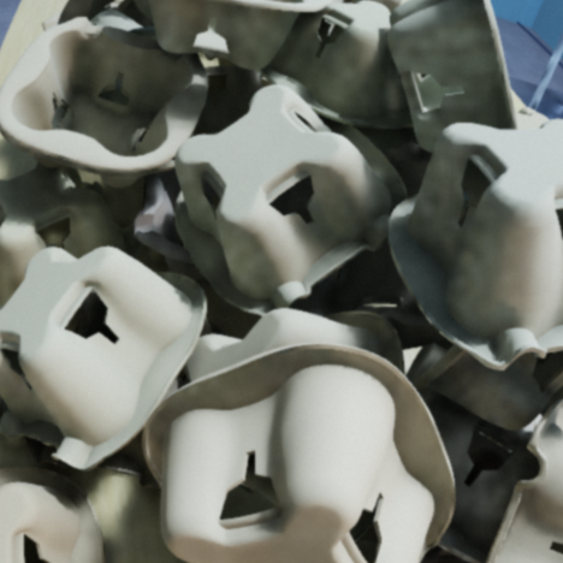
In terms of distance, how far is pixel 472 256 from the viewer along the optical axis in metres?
0.166

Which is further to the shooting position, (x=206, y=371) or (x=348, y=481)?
(x=206, y=371)

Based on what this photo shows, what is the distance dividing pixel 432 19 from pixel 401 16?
1.87 inches

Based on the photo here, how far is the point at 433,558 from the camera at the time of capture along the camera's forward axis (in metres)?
0.199

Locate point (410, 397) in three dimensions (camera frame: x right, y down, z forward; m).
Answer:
(0.042, 0.036, 0.169)

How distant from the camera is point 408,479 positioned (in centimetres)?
17.8

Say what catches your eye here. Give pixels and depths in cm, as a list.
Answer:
- moulded pulp packaging (513, 273): 15.6 cm
- beige pulp cup carrier (286, 413): 16.1 cm

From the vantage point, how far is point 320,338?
0.647 feet

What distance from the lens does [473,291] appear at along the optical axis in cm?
16.7

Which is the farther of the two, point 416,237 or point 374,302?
point 374,302

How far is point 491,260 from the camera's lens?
159mm

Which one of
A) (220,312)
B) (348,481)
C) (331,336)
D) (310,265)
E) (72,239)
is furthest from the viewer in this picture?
(220,312)

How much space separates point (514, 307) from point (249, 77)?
252 millimetres

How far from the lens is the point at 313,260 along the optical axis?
0.249 m

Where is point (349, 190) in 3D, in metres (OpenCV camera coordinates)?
(0.029, -0.039, 0.228)

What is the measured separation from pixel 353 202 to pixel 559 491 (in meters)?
0.143

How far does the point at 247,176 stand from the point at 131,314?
0.075 m

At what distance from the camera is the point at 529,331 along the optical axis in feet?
0.532
